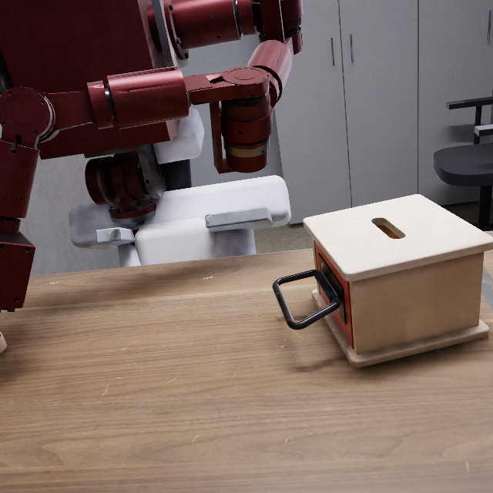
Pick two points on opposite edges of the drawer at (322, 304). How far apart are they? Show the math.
Physical size ≈ 7.4 cm
Edges: (293, 329), (349, 283)
Apparent size = √((349 - 293)² + (329 - 283)²) = 72 px
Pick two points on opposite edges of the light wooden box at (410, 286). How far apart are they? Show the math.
Physical size ≈ 18.2 cm
Edges: (391, 199), (425, 351)
Apparent size = √((425 - 391)² + (351 - 199)²) = 156 px
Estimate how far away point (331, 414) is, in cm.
41.3
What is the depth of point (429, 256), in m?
0.421
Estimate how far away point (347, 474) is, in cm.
35.7
